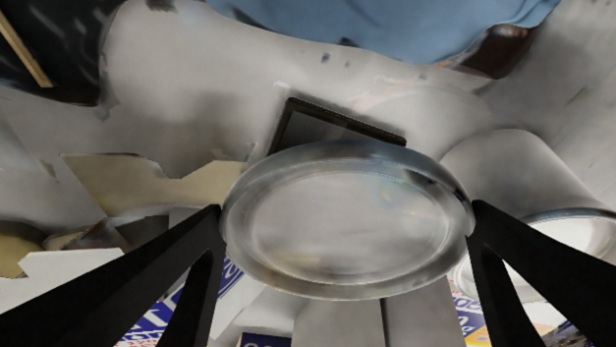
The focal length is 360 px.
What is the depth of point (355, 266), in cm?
14.4
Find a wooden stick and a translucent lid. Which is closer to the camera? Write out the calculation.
Wooden stick: pixel (38, 75), depth: about 17.5 cm
Translucent lid: pixel (401, 244), depth: about 13.1 cm
Compare the depths: 13.1 < 17.5
Closer to the camera: translucent lid
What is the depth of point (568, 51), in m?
0.179
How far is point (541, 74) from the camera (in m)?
0.188
